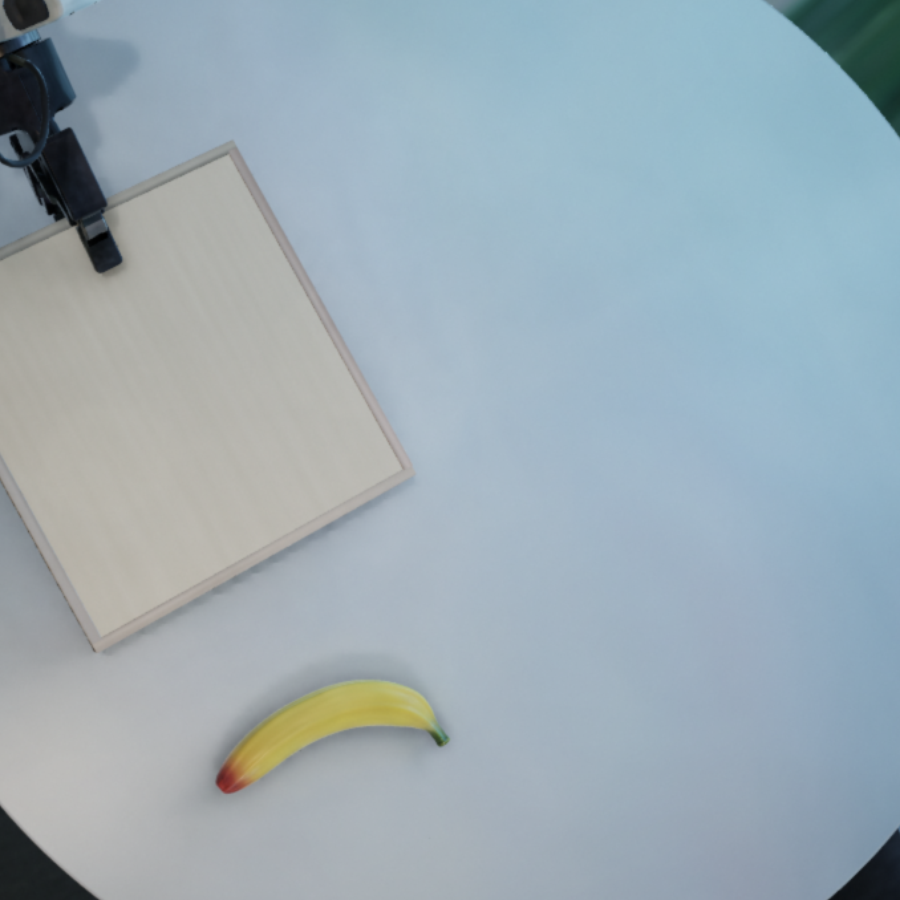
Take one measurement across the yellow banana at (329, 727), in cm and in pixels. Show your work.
Physical span ≈ 15.6 cm
Opposite edges: (233, 749), (429, 706)
Span in the image = sqrt((429 - 233)^2 + (749 - 706)^2) = 201 px
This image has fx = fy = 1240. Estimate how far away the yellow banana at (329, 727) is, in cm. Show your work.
Depth = focal length * physical span / span in the image = 1240 * 15.6 / 201 = 96.2 cm
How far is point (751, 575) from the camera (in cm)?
105.4
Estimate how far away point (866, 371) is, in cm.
111.4
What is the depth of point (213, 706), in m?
0.96
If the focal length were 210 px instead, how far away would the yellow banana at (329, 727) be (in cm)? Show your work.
Depth = focal length * physical span / span in the image = 210 * 15.6 / 201 = 16.3 cm
